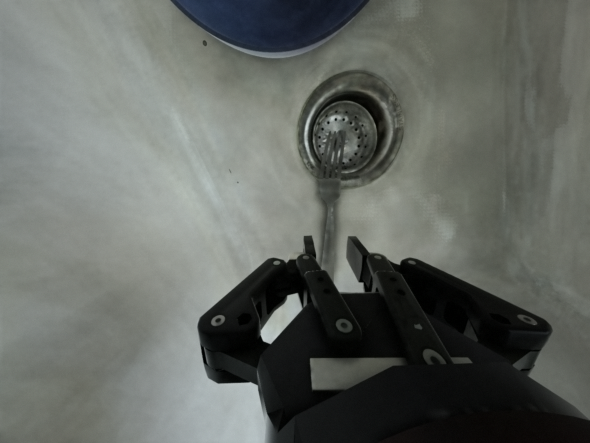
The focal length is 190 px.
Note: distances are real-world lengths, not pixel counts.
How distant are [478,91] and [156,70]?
30.6 cm

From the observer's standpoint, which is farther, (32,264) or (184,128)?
(184,128)

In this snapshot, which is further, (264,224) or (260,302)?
(264,224)

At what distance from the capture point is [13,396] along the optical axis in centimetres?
7.6

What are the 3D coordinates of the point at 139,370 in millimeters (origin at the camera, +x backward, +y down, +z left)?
(-118, 91, 95)

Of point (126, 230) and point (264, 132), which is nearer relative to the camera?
point (126, 230)

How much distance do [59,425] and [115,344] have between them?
0.032m

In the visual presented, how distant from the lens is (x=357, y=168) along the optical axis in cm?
23.3

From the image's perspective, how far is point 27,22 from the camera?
112 millimetres

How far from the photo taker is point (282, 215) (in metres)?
0.236

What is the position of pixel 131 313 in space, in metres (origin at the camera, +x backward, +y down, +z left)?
(-0.122, 0.058, 0.104)

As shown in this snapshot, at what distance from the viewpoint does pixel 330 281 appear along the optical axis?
0.091 m

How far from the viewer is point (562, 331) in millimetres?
201

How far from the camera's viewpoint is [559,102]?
0.170 m

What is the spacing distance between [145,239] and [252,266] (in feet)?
0.423

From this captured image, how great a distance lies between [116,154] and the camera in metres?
0.142

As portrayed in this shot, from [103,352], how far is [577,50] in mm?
390

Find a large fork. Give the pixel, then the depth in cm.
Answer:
(330, 194), 22.6 cm
